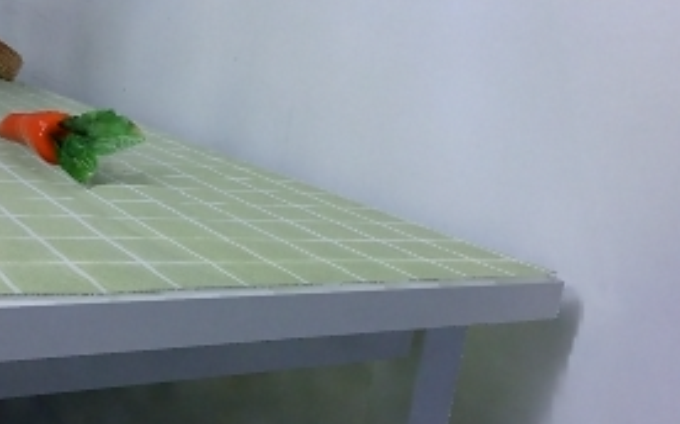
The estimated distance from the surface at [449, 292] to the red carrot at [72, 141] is 29.6 cm.
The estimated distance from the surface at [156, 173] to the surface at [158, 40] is 37.8 cm.
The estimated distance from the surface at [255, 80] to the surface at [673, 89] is 43.2 cm.
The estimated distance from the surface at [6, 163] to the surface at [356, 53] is 31.3 cm.
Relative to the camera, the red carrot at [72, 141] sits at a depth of 63.4 cm.
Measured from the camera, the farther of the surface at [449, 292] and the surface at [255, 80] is the surface at [255, 80].
